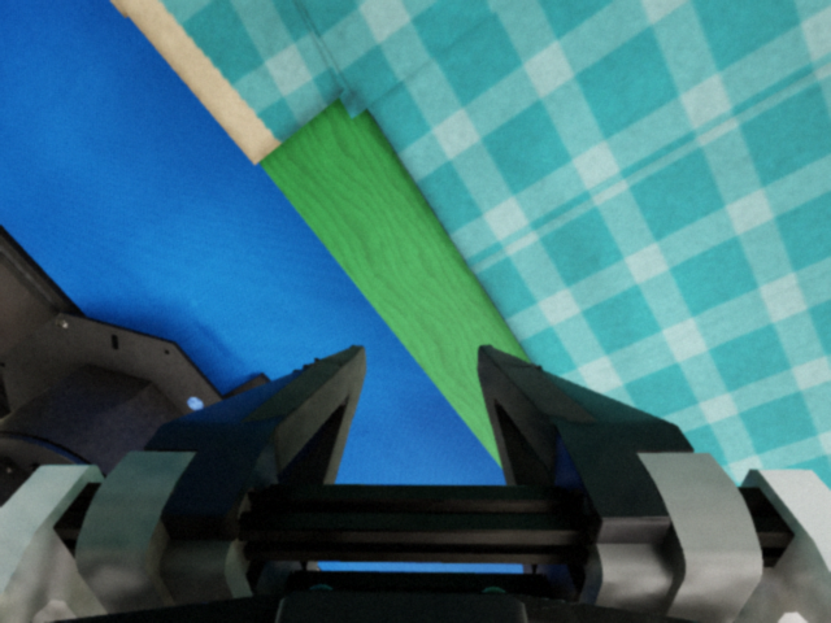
With respect to the fingers, the point at 635,362 is located on the right.
The horizontal and vertical correction to target the point at 808,379 is 17 centimetres right and 3 centimetres down.
For the jaws to reach the board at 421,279, they need to travel 0 centimetres left, 0 centimetres up and 6 centimetres forward.
Relative to my fingers, the point at 603,330 is on my right.
Moving straight along its axis, the tool tip reaches the level of the point at 635,362 after 4 centimetres.
